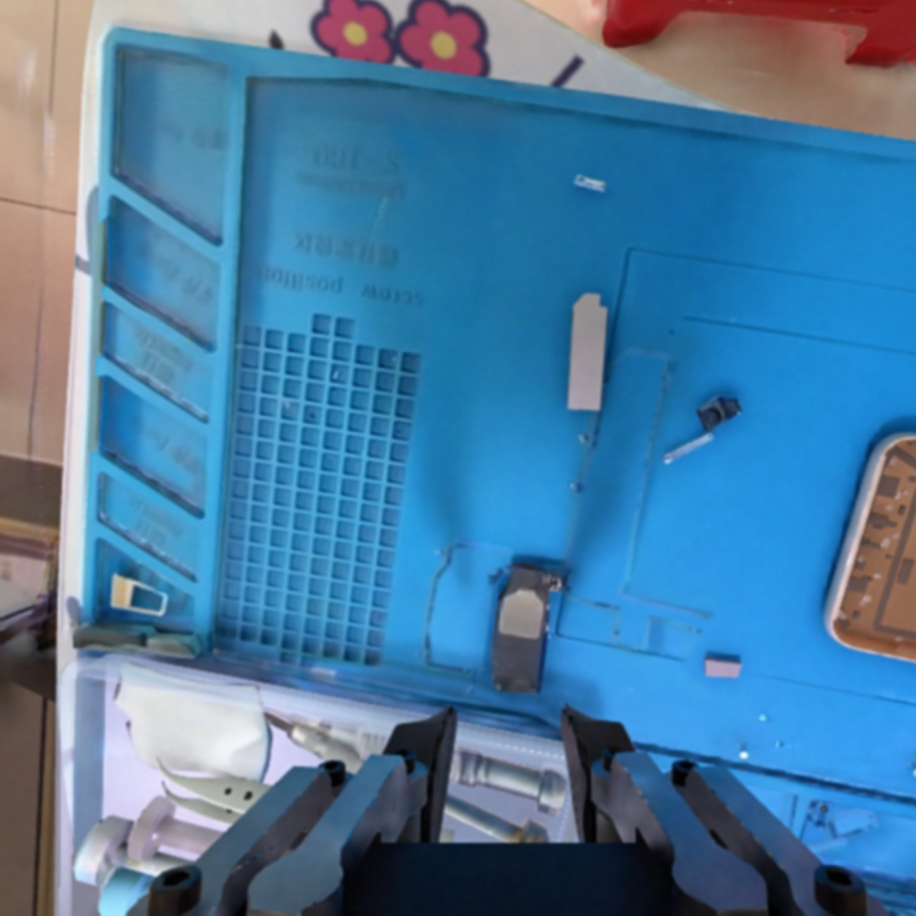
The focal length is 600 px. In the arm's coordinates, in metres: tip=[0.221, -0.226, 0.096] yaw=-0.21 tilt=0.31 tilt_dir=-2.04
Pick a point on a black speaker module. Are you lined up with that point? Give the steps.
Black speaker module: at (521, 622)
Going straight down, the gripper lands at: (517, 652)
Error right in the image ≈ 0.001 m
Error up in the image ≈ 0.013 m
Image right, in the arm's axes = (cos(yaw), sin(yaw)) = (cos(-0.21), sin(-0.21)) = (0.978, -0.208)
Image up, in the arm's axes = (-sin(yaw), cos(yaw)) = (0.208, 0.978)
Move = error right × image right + error up × image up = 0.001 × (0.978, -0.208) + 0.013 × (0.208, 0.978) = (0.004, 0.013) m
Target = tip + move = (0.221, -0.226) + (0.004, 0.013) = (0.225, -0.213) m
Length of the move = √(0.004² + 0.013²) = 0.014 m
Lined up (within 0.02 m)? 0.014 < 0.02, so yes
